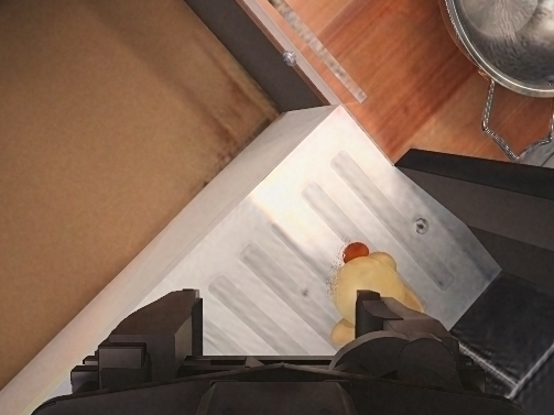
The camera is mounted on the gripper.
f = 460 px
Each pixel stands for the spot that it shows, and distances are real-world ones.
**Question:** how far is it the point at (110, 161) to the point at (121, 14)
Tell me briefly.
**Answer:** Estimated: 8.0 cm.

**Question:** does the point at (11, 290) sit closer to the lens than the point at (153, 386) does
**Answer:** no

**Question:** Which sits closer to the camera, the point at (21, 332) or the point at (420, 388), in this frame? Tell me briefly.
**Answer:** The point at (420, 388), by the look of it.

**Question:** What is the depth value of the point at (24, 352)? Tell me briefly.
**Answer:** Roughly 26.9 cm.

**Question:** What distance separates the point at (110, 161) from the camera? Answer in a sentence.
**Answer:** It's roughly 26.6 cm from the lens.

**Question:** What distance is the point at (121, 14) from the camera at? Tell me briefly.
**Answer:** Approximately 25.4 cm.

